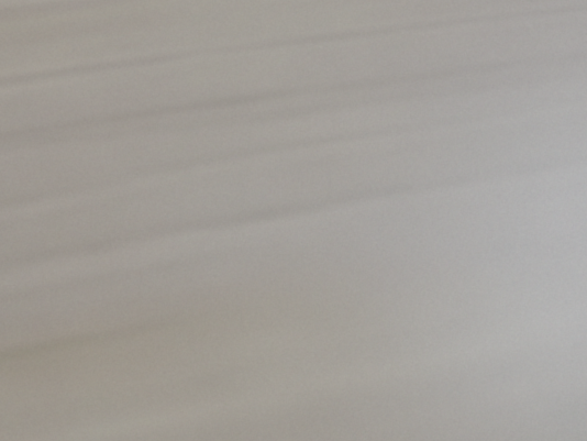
[request] closer one? the point at x=381, y=113 / the point at x=0, y=273
Tell me briefly.
[reply] Closer: the point at x=0, y=273
[request] How far does the camera sit from the point at x=169, y=244 (meters)? Tell me briefly.
[reply] Maybe 0.292m.
[request] Compare the point at x=349, y=35 with the point at x=345, y=348: which one is closer to the camera? Answer in a sentence.
[reply] The point at x=345, y=348 is closer to the camera.
[request] Guess how far the point at x=510, y=20 is from the lens. (Unit: meters) Tell me briefly.
[reply] Maybe 0.363m.
[request] What's the camera depth reading for the point at x=421, y=70 (meters)? Tell me briefly.
[reply] 0.344m from the camera.
[request] How far does the point at x=349, y=35 sit from the point at x=381, y=113 (meters)? Answer in a sentence.
[reply] It's about 0.042m.
